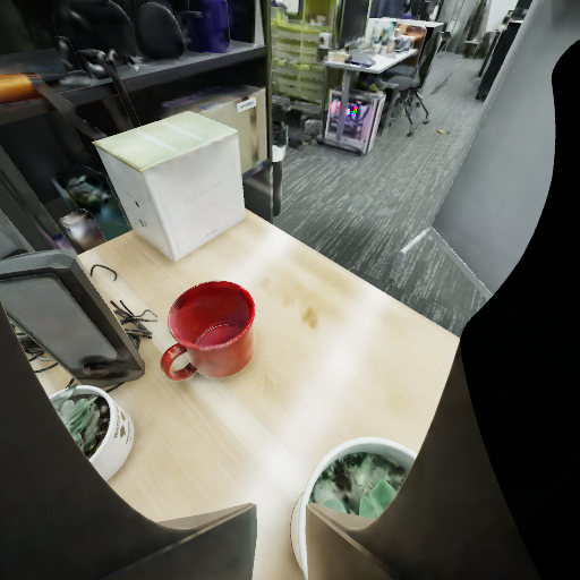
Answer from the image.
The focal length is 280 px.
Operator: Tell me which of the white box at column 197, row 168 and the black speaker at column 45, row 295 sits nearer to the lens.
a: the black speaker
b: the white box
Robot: a
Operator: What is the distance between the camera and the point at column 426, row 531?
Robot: 19 mm
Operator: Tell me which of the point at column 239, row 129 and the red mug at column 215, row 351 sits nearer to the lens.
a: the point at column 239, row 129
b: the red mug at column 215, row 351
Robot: b
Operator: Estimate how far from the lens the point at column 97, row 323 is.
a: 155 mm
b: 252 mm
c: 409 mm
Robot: b
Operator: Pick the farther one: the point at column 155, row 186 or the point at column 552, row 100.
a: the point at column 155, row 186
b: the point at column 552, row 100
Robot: b
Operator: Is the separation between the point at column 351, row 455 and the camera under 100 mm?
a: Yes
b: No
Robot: b
